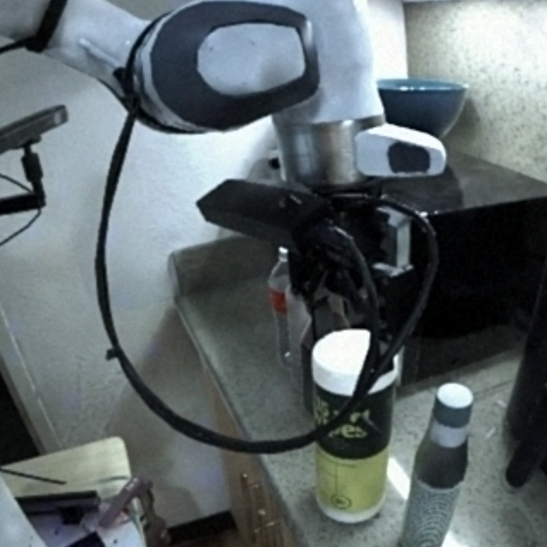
closer to viewer the point at (x=102, y=482) vs the point at (x=171, y=174) = The point at (x=102, y=482)
closer one (the point at (x=317, y=448), the point at (x=107, y=408)) = The point at (x=317, y=448)
depth reading for the point at (x=90, y=360) = 105.7 cm
the point at (x=141, y=212) ↔ the point at (x=171, y=174) distance = 9.6 cm
camera-to-point at (x=141, y=212) distance = 98.2 cm
measured depth of the point at (x=522, y=241) = 67.4 cm
